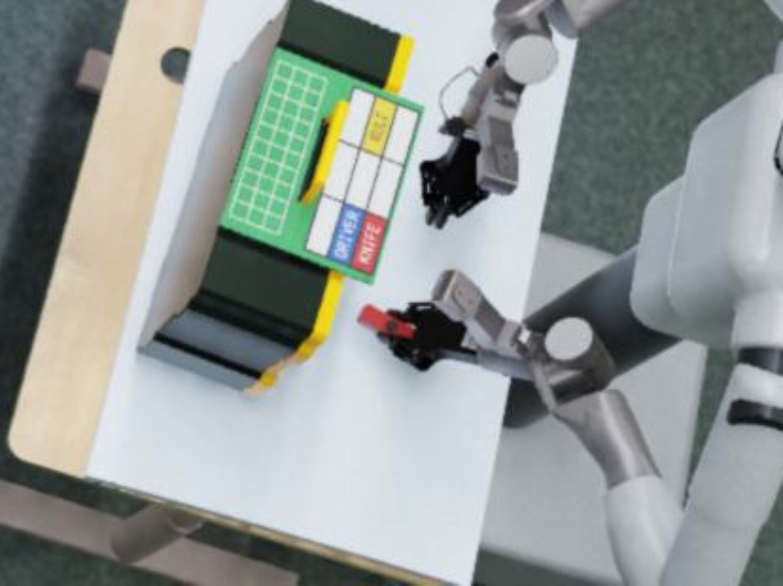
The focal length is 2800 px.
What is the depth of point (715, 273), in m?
3.063
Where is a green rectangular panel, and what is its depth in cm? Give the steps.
Pixel: (373, 140)
Edge pixels: (246, 141), (400, 190)
Size in pixels = sqrt((400 - 246)**2 + (190 - 141)**2) = 162 px
Physical size ~ 19.0 cm
Distance from the camera = focal length * physical size / size in pixels = 2800 * 19.0 / 162 = 328.4 cm
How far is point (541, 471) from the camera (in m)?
3.909
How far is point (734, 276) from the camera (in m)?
3.033
